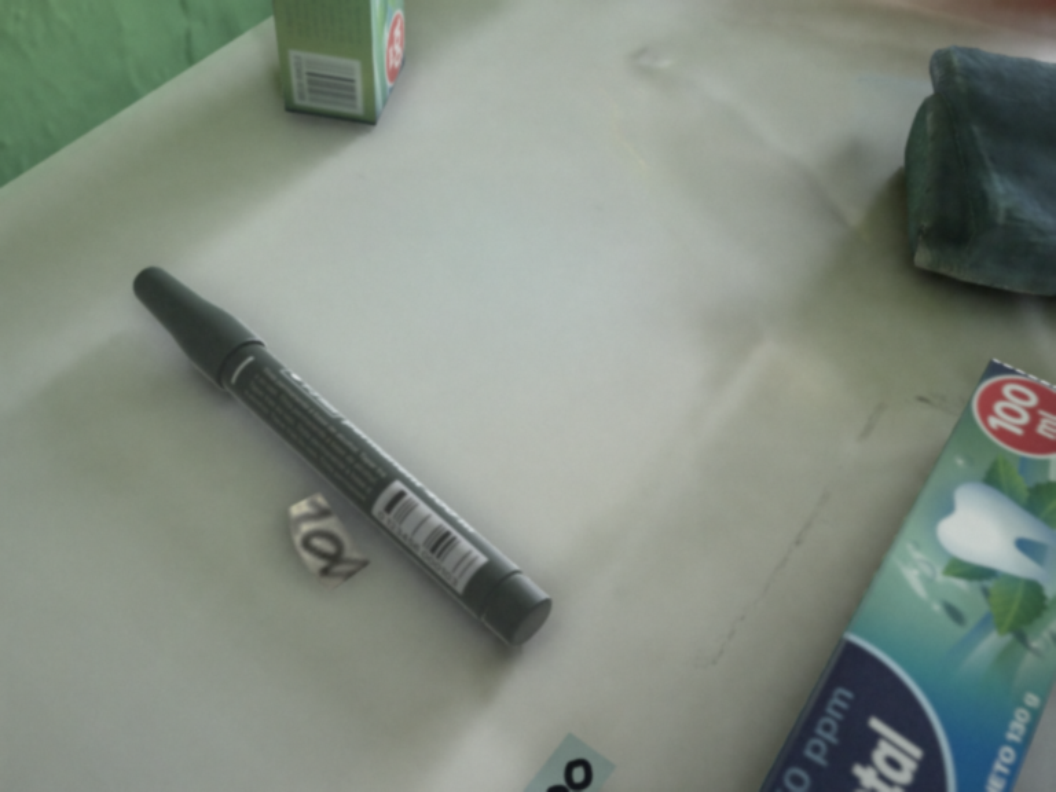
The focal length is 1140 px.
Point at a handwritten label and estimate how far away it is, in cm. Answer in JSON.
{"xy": [307, 519], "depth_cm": 27.6}
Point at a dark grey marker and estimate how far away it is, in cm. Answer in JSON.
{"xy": [407, 524], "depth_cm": 26.7}
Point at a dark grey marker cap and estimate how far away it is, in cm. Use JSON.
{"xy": [209, 325], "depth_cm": 30.1}
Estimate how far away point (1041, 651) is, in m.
0.23
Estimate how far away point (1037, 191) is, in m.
0.34
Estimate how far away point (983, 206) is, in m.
0.33
